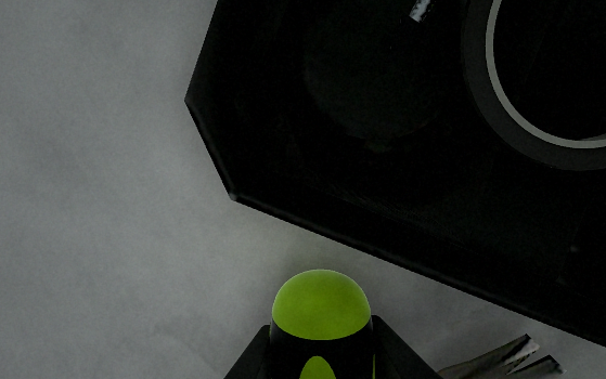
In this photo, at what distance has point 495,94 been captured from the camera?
0.069 meters

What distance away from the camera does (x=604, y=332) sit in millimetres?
78

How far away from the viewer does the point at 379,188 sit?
9.9 cm

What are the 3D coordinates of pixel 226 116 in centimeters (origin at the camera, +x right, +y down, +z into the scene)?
(-1.5, -1.4, 6.9)

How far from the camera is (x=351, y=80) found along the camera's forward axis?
7.7 centimetres

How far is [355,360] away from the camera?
0.086m

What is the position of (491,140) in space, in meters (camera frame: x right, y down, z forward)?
(0.039, -0.010, 0.074)

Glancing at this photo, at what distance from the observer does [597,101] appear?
0.073 meters

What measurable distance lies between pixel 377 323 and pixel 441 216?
1.28 inches

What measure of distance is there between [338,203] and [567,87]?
5.2 centimetres

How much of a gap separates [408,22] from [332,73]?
18 mm

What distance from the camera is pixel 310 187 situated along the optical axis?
0.235 ft

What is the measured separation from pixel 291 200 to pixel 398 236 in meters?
0.023

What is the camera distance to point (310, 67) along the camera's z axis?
0.076 meters

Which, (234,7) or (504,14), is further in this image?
(504,14)

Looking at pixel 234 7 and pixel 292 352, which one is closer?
pixel 234 7

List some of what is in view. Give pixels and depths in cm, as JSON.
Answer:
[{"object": "black tape roll", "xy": [472, 67], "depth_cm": 6.8}]
